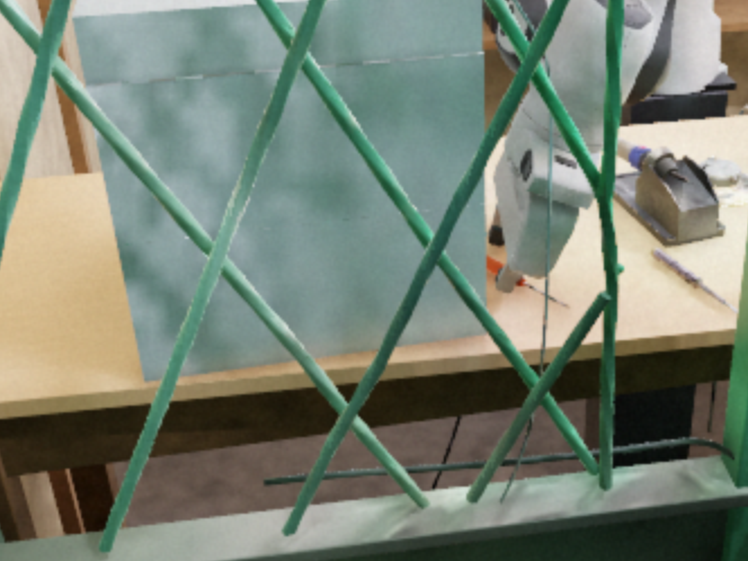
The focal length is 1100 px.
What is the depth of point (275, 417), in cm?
100.3
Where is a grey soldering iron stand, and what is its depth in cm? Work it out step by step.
Position in the image: (686, 206)
Endpoints: (646, 229), (702, 168)
Size in the image = sqrt((702 - 646)^2 + (229 - 168)^2) = 83 px
Actual size ≈ 8.8 cm
Depth = focal length * actual size / size in the image = 1100 * 8.8 / 83 = 116.6 cm
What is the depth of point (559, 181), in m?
0.974
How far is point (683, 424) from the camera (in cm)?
181.2
